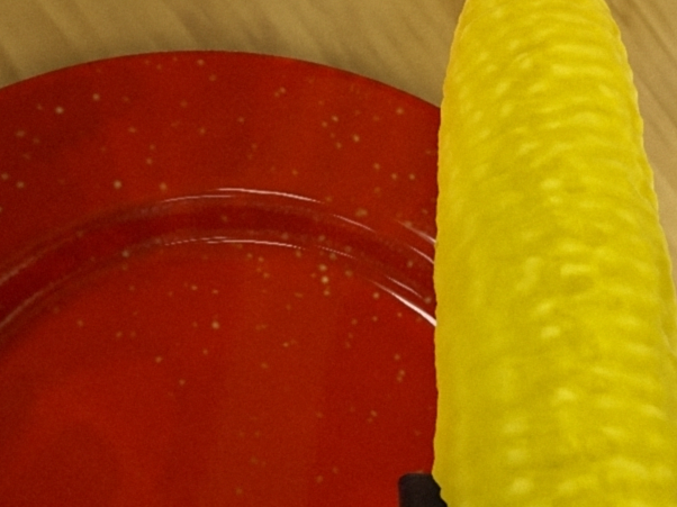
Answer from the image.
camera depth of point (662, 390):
152 millimeters
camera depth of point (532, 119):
181 millimeters
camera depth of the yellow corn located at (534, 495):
142 millimeters
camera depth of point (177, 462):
254 millimeters
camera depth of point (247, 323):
271 millimeters
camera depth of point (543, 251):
164 millimeters
